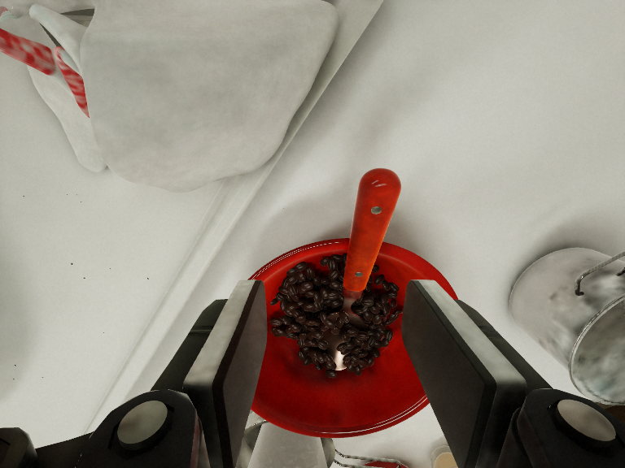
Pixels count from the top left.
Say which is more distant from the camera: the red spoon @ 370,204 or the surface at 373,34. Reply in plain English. The surface at 373,34, I'd say.
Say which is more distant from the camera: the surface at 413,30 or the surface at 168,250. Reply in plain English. The surface at 168,250, I'd say.
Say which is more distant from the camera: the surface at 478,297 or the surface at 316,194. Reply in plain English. The surface at 478,297, I'd say.
